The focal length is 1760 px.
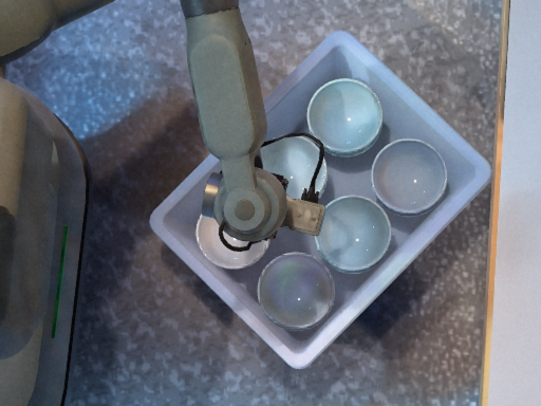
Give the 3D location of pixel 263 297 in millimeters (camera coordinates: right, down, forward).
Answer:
(-10, 139, 2582)

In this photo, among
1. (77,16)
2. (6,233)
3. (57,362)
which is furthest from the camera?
(57,362)

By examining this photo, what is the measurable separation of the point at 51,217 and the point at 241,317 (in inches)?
16.35

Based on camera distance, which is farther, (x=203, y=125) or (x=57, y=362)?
(x=57, y=362)

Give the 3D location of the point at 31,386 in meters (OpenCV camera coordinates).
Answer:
(-0.328, 0.251, 2.405)

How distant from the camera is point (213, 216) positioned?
222.5 cm

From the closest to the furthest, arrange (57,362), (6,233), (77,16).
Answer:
(6,233)
(77,16)
(57,362)

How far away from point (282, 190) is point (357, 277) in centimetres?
45.7

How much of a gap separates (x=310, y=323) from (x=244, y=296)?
0.110 metres

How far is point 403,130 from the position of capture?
104.27 inches

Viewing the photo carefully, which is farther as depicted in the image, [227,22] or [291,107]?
[291,107]

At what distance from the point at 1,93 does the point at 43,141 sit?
0.130 meters

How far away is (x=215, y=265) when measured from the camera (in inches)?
103.21

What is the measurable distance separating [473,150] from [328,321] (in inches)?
13.10

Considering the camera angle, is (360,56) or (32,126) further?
(360,56)

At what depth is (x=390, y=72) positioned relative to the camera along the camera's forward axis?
8.442ft

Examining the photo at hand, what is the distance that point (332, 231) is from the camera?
103.15 inches

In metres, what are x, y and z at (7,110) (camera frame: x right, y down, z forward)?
(-0.287, -0.101, 1.917)

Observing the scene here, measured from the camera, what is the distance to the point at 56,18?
6.656 feet

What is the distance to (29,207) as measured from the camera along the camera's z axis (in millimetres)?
1979

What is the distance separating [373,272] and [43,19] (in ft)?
2.720

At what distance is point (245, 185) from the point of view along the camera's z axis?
7.176 ft

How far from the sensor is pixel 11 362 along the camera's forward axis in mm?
2397
